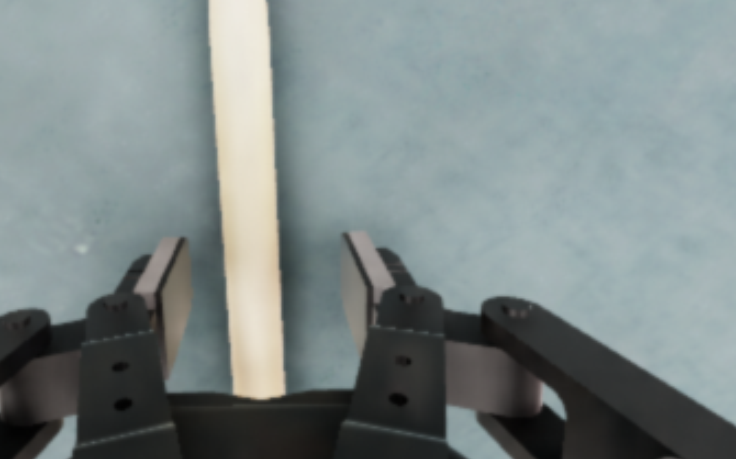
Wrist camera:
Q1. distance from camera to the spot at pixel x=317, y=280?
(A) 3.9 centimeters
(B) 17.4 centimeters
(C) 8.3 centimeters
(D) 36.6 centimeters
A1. B

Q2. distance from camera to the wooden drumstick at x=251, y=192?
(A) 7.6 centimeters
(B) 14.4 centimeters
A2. B

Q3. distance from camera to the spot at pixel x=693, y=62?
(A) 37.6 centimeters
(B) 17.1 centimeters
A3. B

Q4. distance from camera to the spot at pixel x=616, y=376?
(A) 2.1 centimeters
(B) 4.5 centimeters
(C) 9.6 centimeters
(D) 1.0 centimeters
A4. C

